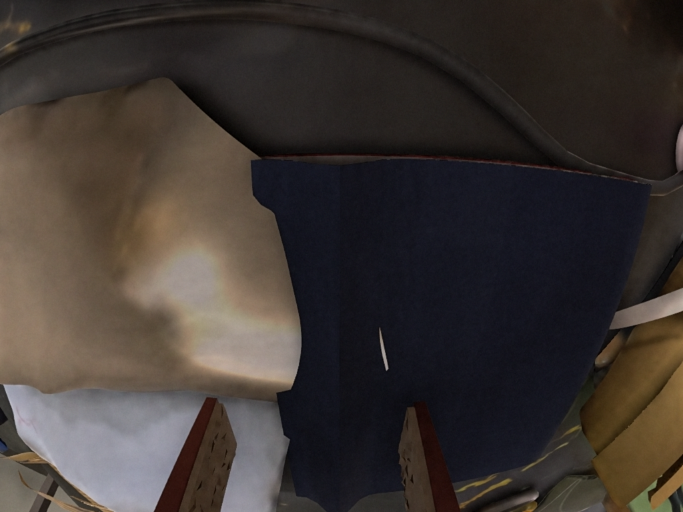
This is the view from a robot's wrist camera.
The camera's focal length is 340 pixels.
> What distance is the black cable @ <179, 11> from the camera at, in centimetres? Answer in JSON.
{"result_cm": 6.5}
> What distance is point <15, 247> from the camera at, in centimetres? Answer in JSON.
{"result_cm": 7.8}
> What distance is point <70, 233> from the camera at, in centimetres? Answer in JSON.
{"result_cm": 7.6}
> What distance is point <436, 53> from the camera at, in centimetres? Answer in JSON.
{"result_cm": 7.3}
